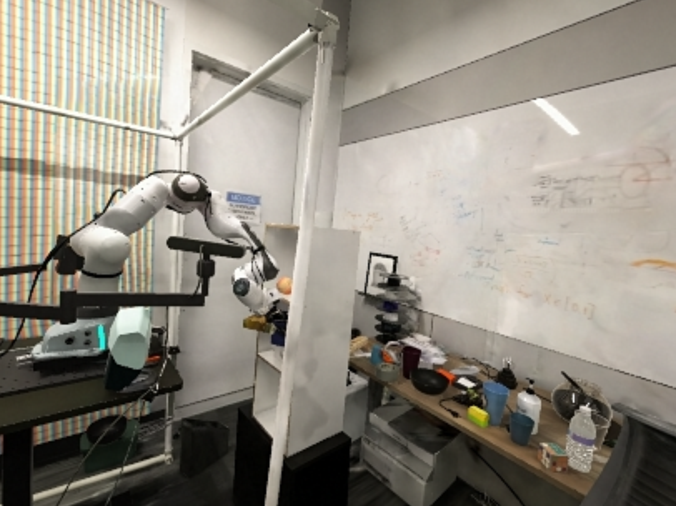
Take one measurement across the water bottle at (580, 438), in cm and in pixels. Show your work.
True size ≈ 19.5 cm
Edge pixels: (576, 469), (585, 406)
Size in pixels = √((585 - 576)² + (469 - 406)²) = 64 px
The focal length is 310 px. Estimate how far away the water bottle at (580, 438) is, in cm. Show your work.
Depth = focal length × true size / size in pixels = 310 × 19.5 / 64 = 94.5 cm
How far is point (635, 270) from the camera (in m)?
1.241
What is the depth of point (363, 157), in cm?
246.9
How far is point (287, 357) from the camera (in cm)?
75.5
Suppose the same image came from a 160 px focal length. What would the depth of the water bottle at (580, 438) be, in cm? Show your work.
Depth = focal length × true size / size in pixels = 160 × 19.5 / 64 = 48.8 cm
